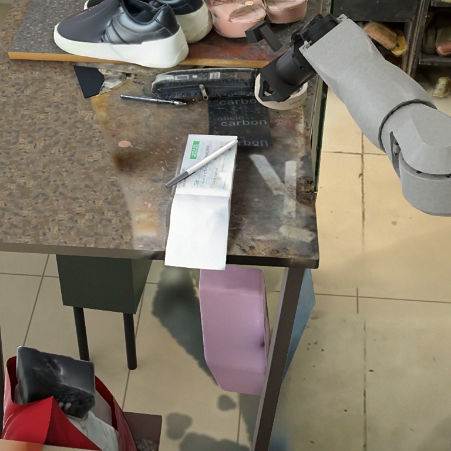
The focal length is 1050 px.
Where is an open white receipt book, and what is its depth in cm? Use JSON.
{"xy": [208, 240], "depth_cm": 174.8}
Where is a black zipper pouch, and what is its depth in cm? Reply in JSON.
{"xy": [219, 86], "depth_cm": 202.3}
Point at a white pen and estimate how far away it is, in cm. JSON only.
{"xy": [191, 169], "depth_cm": 185.7}
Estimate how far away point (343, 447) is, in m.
2.77
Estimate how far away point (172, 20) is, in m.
2.04
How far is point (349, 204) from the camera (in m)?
3.46
